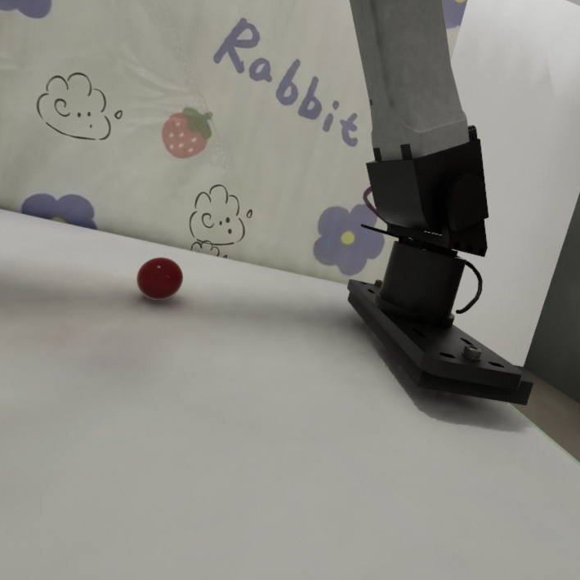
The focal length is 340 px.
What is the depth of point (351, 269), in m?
0.588
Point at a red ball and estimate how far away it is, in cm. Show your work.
Location: (160, 275)
Edges: (144, 263), (175, 293)
Span in pixels = √((175 − 144)² + (293 − 263)²) = 43 px
Physical span ≈ 3.5 cm
Depth = focal length × physical span ÷ span in pixels = 340 × 3.5 ÷ 43 = 27.7 cm
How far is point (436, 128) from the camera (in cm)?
23.8
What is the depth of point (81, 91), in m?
0.485
